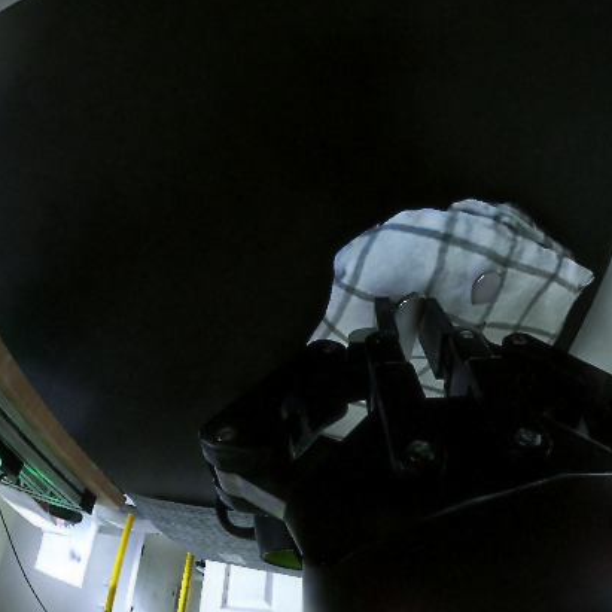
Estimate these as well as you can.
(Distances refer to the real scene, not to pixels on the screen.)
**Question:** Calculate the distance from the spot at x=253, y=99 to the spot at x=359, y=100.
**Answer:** approximately 49 millimetres

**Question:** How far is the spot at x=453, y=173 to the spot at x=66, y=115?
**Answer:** approximately 212 millimetres

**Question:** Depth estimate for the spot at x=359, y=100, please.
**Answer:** approximately 153 millimetres

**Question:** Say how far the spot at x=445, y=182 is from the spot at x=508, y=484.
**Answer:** approximately 151 millimetres

